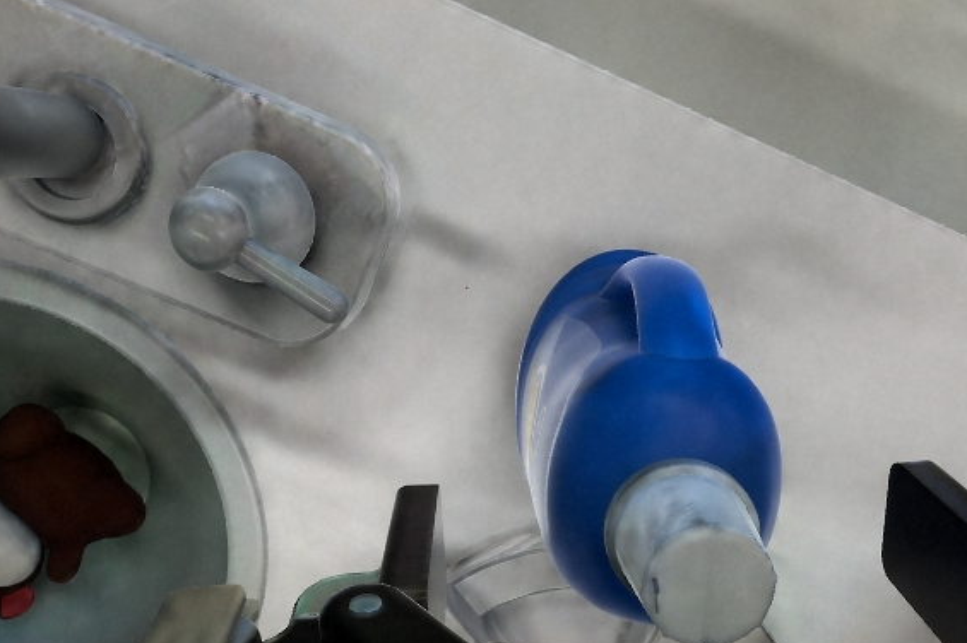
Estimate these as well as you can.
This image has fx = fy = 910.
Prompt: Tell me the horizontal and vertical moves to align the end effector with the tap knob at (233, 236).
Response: Slide 8.1 centimeters to the left and 4.5 centimeters up.

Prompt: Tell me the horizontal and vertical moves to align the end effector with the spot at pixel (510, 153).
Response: Slide 2.4 centimeters to the left and 5.6 centimeters up.

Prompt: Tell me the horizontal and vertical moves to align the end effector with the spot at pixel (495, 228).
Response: Slide 2.8 centimeters to the left and 3.7 centimeters up.

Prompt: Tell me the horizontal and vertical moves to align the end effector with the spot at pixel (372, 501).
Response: Slide 6.4 centimeters to the left and 4.0 centimeters down.

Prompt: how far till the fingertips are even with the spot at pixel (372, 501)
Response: 8.2 centimeters along the approach axis.

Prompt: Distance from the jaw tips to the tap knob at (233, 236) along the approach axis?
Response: Estimated 2.6 centimeters.

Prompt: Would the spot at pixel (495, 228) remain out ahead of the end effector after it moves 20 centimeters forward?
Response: nope

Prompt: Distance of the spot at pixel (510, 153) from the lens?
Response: The camera is 23.9 centimeters from the spot at pixel (510, 153).

